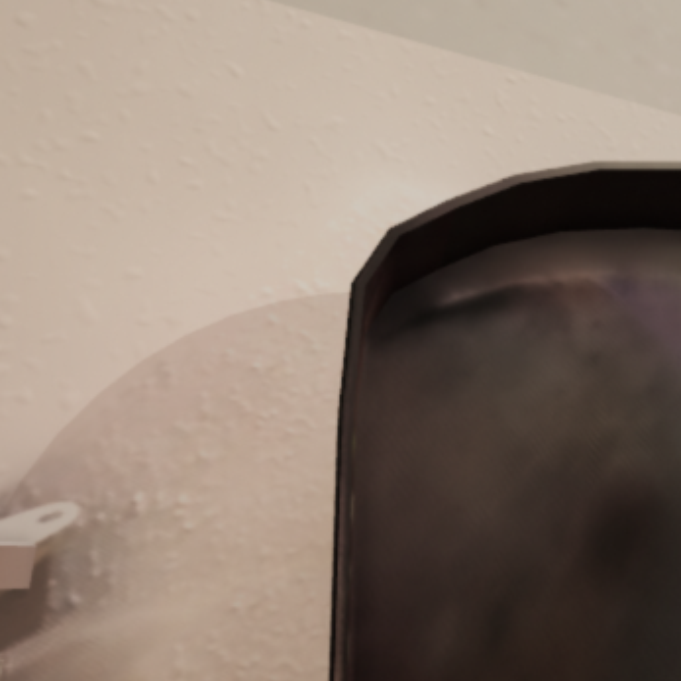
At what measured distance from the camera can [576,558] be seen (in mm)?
146

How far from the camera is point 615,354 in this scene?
173 mm

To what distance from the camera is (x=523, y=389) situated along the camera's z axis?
0.548ft

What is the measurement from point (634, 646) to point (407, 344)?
0.410 ft

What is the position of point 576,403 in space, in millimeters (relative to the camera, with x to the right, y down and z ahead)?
(82, 21, 166)

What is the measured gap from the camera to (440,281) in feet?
0.59

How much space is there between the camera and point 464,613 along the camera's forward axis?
0.14 m

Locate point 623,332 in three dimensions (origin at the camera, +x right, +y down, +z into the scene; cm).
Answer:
(10.3, -0.3, 17.6)

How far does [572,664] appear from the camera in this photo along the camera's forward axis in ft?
0.44

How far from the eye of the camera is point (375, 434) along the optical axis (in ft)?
0.53

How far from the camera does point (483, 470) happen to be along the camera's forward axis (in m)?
0.16

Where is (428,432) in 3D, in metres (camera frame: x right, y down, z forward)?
(0.029, 0.030, 0.162)

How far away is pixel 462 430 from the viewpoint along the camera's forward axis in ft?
0.53

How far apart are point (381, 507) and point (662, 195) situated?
0.14 meters

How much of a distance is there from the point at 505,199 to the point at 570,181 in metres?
0.02

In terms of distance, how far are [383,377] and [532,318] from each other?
0.06m

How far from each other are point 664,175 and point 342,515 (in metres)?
0.15
